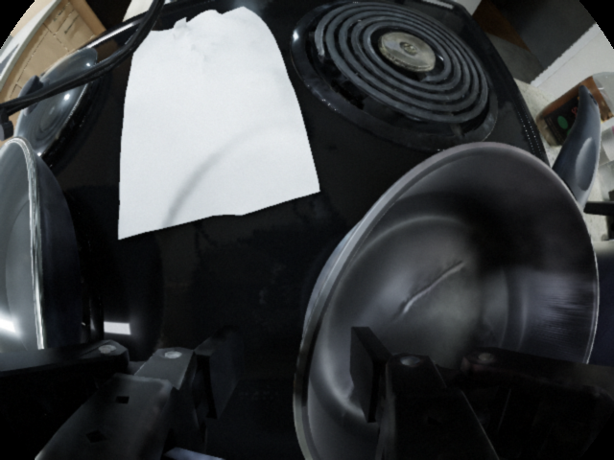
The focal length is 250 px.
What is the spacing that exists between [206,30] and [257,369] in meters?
0.335

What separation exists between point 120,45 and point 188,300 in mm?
347

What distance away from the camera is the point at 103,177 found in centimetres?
17.0

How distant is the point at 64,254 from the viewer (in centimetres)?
11.0

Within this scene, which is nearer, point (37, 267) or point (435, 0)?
point (37, 267)

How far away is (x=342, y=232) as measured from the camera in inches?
6.59

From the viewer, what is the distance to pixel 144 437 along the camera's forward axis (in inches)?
0.62

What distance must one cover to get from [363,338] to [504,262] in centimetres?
15.6

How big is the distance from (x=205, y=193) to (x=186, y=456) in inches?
6.58

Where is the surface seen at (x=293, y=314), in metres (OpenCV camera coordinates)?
(-0.009, 0.057, 0.159)

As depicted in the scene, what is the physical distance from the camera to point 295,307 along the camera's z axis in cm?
15.9

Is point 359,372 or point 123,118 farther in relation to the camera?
point 123,118

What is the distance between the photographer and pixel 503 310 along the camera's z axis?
0.145m

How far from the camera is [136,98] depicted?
0.587 ft

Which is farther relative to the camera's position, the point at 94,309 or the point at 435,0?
the point at 435,0

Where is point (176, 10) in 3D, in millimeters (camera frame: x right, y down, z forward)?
(-178, -300, 203)

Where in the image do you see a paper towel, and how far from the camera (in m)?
(178, 136), 0.172 m

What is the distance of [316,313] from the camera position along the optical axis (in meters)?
0.068
